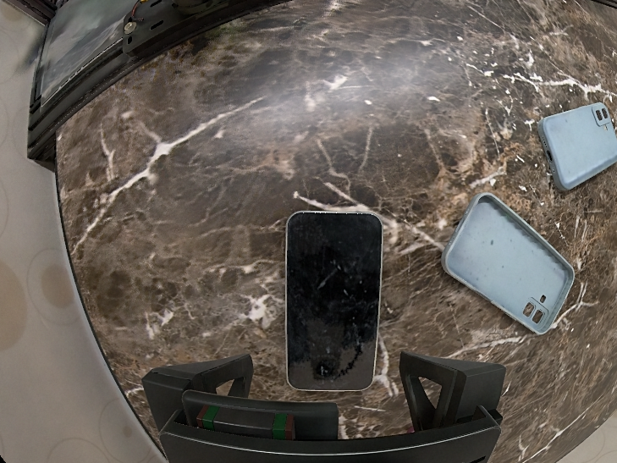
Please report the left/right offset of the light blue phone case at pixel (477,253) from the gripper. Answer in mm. My estimate is 125 millimetres right.
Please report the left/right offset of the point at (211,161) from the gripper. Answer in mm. My estimate is 93 millimetres left.
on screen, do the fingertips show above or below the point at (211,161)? The fingertips appear below the point at (211,161) in the photo.
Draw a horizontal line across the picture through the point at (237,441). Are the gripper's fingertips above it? Yes.
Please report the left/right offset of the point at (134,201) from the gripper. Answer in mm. My estimate is 173 millimetres left.
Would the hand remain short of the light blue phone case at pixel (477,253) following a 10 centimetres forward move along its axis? no
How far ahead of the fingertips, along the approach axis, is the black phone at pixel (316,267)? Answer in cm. Close to 4.7 centimetres.
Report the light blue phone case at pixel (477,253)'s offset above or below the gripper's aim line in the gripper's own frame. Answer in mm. You'd move 62 millimetres up.
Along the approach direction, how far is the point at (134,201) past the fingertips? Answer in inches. 2.4 inches.
